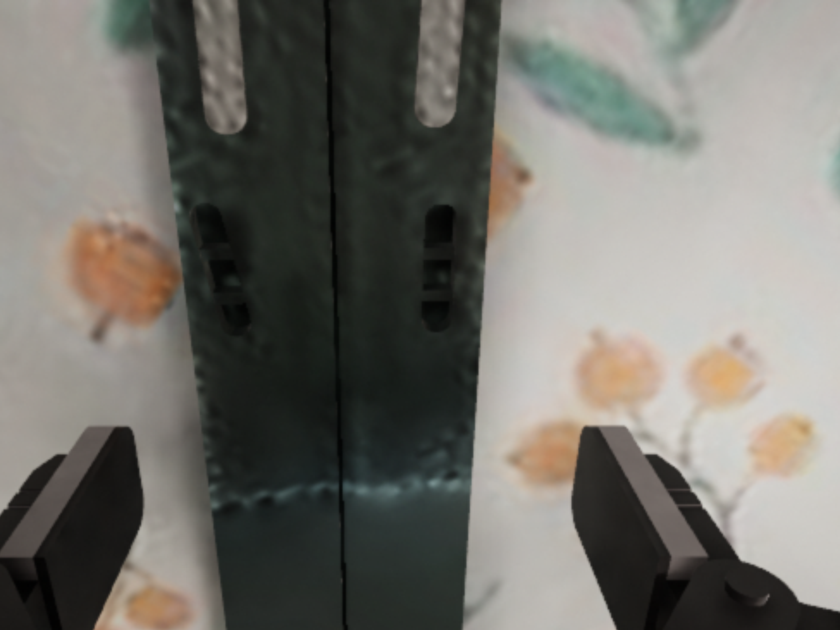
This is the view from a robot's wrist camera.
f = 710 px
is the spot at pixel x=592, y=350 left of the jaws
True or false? false
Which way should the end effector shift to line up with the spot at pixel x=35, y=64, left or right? left
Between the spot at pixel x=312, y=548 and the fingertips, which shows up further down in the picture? the spot at pixel x=312, y=548
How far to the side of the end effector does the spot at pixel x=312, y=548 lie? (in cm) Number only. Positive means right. -1.2
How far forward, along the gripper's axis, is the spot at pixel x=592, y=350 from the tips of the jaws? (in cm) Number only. 3.8
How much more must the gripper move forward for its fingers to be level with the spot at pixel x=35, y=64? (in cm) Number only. 3.5
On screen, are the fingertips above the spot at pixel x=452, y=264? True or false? false
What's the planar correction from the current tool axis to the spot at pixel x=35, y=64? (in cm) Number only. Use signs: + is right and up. -6.4, 6.9
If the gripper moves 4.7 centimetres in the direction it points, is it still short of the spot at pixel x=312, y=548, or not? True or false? false
